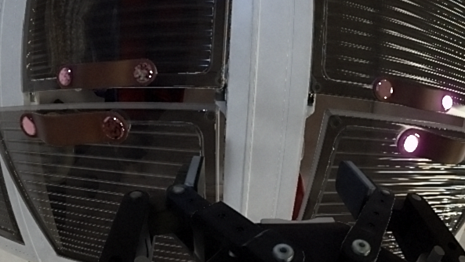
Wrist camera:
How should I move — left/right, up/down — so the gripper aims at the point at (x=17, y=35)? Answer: 23.8 cm left and 11.4 cm up to line up with the point at (x=17, y=35).
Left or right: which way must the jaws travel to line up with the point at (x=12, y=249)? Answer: Hmm, left.
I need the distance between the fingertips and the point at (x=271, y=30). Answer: Close to 9.7 cm.
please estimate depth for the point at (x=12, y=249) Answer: The point at (x=12, y=249) sits about 25.1 cm away.
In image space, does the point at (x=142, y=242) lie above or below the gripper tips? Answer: In the picture, the point at (x=142, y=242) is below the gripper tips.
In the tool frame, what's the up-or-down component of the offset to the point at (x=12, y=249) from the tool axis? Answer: 15.6 cm down in the tool frame.
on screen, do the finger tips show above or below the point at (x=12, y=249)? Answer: The finger tips appear above the point at (x=12, y=249) in the picture.
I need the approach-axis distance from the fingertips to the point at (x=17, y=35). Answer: 5.4 cm ahead.
